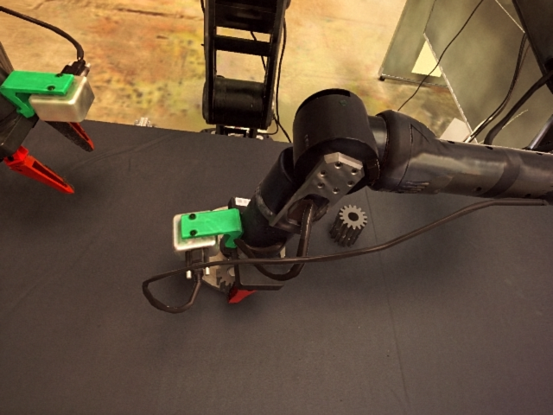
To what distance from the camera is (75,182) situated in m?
0.52

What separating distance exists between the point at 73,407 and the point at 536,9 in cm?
61.6

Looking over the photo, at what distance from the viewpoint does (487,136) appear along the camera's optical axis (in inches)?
14.73

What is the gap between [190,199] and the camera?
531mm

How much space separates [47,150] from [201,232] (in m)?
0.38

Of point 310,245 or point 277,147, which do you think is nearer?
point 310,245

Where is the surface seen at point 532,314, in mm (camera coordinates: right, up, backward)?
(372, -155, -501)

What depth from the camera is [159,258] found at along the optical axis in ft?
1.53

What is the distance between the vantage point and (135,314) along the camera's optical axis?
42.0 centimetres

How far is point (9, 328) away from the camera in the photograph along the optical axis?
0.39 meters

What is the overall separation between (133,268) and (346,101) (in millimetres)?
349

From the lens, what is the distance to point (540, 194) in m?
0.28

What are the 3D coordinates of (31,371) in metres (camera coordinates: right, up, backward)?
(-0.263, -0.176, -0.370)

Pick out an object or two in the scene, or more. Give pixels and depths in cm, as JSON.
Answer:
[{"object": "planetary gear", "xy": [346, 222], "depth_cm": 48.4}]

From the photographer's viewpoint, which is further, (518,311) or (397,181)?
(518,311)

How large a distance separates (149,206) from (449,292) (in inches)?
18.03

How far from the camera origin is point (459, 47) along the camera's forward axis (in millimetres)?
1726

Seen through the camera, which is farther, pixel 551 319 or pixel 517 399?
pixel 551 319
